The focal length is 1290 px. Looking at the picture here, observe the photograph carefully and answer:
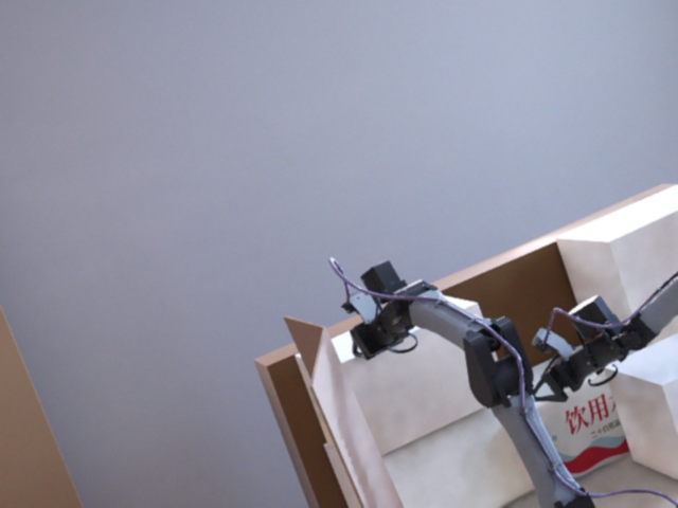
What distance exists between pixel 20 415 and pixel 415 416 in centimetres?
135.1

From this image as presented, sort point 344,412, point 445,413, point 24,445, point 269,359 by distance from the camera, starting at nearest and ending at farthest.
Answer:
point 344,412 → point 445,413 → point 269,359 → point 24,445

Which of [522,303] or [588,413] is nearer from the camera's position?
[588,413]

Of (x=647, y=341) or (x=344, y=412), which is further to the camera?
(x=647, y=341)

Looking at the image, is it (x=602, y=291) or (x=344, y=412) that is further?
(x=602, y=291)

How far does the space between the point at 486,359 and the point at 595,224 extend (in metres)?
0.93

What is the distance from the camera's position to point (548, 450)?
215.4cm

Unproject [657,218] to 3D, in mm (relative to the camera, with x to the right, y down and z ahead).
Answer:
(693, -77, 2817)

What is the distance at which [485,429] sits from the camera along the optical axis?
8.801 ft

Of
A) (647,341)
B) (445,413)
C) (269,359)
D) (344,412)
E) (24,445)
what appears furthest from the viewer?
(24,445)

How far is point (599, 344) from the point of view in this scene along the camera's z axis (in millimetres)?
2519

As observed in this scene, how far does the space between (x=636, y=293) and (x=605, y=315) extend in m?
0.32

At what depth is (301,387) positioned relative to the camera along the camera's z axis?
2.82 metres

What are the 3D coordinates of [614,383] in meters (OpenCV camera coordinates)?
(0.564, 0.265, 2.644)

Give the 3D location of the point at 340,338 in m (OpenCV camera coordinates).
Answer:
(0.003, 0.180, 2.761)

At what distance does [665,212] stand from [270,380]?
94.3 centimetres

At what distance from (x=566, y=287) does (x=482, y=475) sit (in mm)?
556

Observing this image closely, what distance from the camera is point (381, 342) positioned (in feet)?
8.09

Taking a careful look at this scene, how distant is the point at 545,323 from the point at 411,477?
0.58 meters

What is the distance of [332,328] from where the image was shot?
2.93 m

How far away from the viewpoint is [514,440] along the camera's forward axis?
2179mm

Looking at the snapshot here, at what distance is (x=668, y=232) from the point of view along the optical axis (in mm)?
2819

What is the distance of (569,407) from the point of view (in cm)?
271.0
